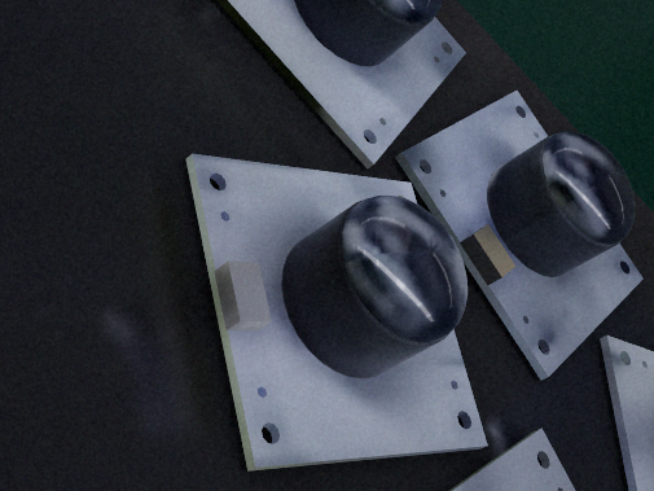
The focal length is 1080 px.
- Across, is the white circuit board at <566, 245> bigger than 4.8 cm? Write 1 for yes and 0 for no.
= 0
